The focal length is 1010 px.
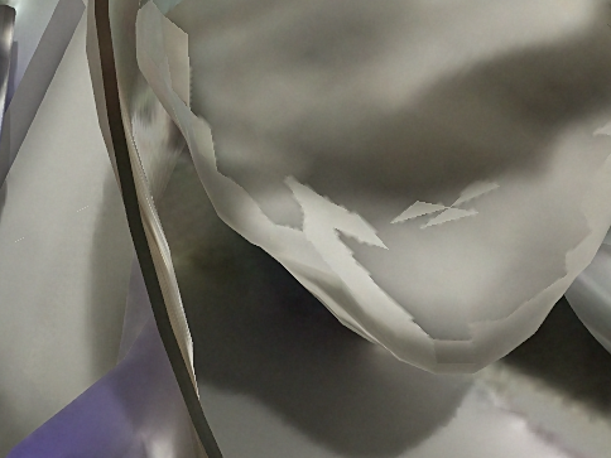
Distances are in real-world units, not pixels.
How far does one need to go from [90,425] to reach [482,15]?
0.388ft

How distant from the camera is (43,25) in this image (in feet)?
1.075

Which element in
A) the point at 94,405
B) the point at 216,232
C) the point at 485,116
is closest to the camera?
the point at 485,116

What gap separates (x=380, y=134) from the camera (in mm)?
181

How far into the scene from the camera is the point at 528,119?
189mm

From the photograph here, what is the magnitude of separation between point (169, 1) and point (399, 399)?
0.461ft

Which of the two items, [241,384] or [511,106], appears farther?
[241,384]

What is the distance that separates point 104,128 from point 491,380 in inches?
6.18

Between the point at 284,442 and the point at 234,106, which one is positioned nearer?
the point at 234,106

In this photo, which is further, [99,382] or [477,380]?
[477,380]

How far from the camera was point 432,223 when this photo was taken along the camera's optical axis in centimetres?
19.1

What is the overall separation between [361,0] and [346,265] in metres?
0.053

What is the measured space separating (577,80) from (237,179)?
0.068m

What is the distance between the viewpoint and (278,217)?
0.657 feet

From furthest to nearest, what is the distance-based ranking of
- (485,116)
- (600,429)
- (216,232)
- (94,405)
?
(216,232)
(600,429)
(94,405)
(485,116)

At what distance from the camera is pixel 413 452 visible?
0.929 feet

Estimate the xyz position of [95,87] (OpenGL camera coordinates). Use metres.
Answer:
(-0.036, 0.024, -0.176)

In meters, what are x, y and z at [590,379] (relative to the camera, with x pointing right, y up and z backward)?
(0.081, -0.043, -0.283)

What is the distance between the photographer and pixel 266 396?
0.294 metres

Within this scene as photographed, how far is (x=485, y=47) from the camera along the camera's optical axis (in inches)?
7.18

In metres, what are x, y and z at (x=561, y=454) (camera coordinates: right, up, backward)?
(0.071, -0.063, -0.277)

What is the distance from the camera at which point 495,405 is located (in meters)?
0.284
